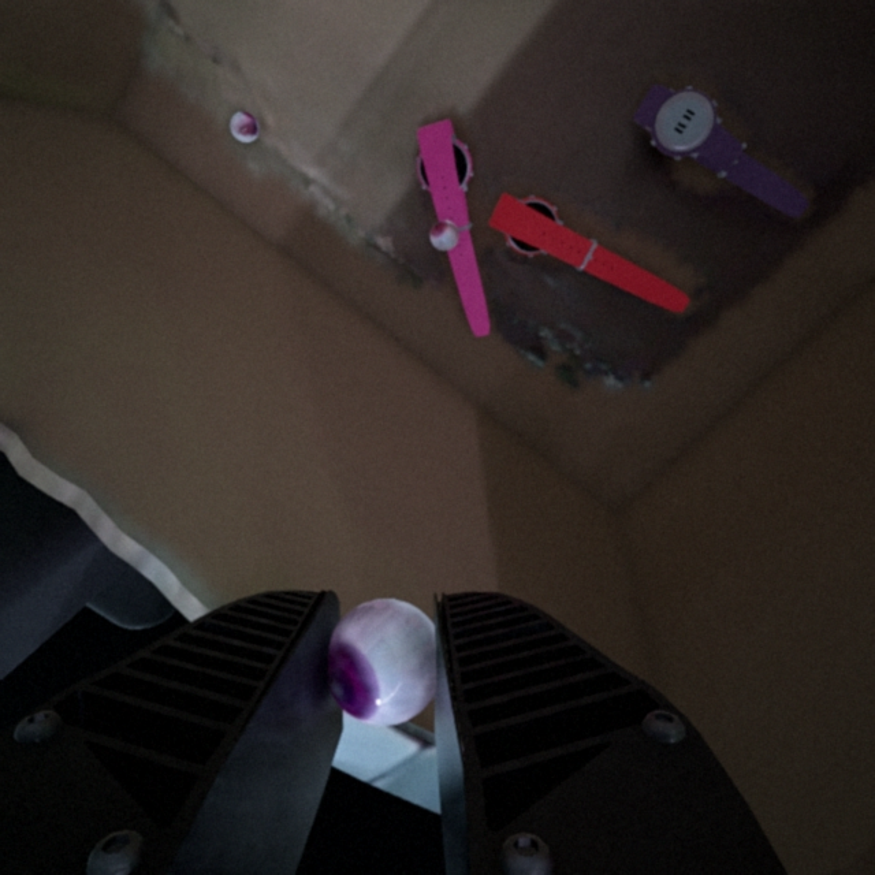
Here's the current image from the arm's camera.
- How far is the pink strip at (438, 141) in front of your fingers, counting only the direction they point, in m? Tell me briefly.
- 0.315 metres more.
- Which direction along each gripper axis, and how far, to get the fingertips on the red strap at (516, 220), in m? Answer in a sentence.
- Shift 0.058 metres right, 0.127 metres up and 0.312 metres forward.
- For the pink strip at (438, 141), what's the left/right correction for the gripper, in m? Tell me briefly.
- About 0.009 metres right.
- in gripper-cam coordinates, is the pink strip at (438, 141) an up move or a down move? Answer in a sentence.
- I'd say up.
